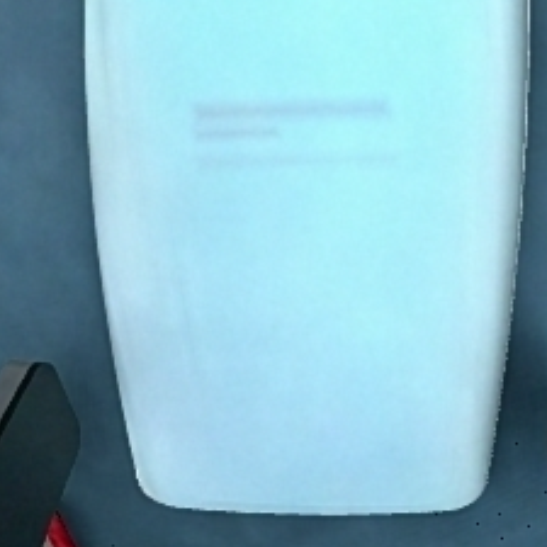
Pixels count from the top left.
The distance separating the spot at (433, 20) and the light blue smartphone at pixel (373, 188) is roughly 1 inch.
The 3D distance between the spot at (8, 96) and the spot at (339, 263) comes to 3 inches.
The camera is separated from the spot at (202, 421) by 4 inches.
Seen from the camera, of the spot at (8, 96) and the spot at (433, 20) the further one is the spot at (8, 96).
